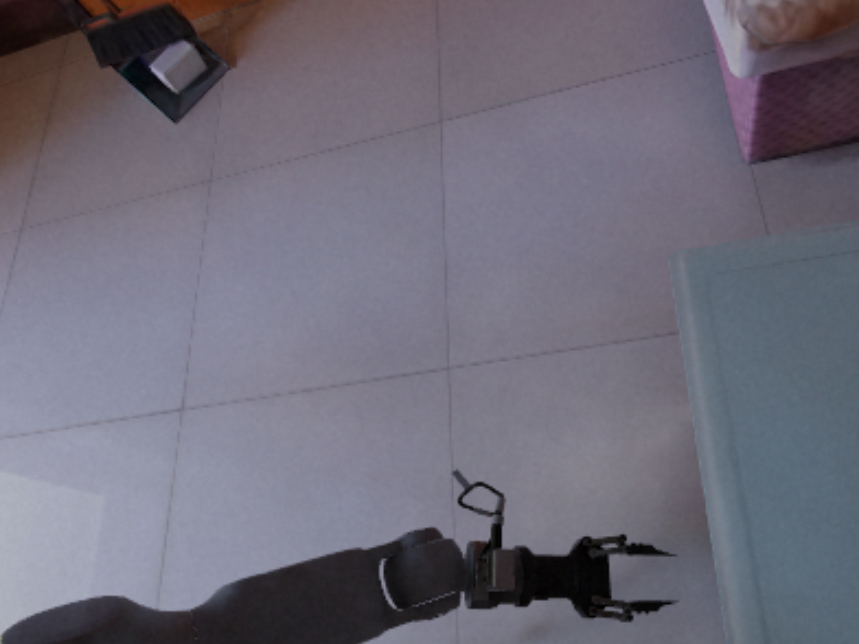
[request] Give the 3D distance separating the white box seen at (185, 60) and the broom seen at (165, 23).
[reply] 0.10 meters
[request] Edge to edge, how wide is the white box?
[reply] 0.13 meters
